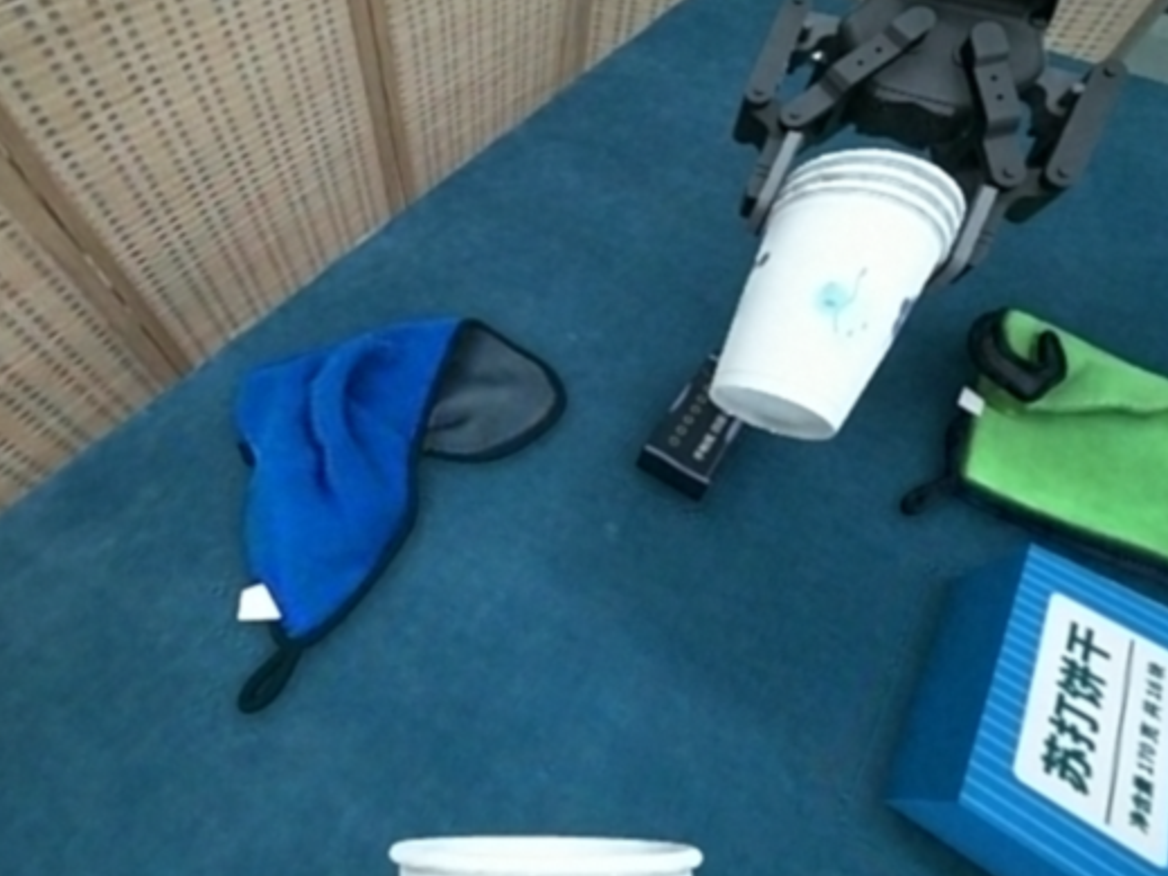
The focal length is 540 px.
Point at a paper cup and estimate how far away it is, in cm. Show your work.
Location: (822, 235)
Endpoints: (751, 270), (891, 339)
Span in the image = sqrt((891 - 751)^2 + (339 - 270)^2) = 156 px
Real span ≈ 6.0 cm
Depth = focal length * real span / span in the image = 540 * 6.0 / 156 = 20.8 cm
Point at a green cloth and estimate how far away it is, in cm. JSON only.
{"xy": [1070, 401], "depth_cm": 39.7}
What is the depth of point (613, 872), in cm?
9.9
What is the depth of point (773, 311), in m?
0.213
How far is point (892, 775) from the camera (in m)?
0.297
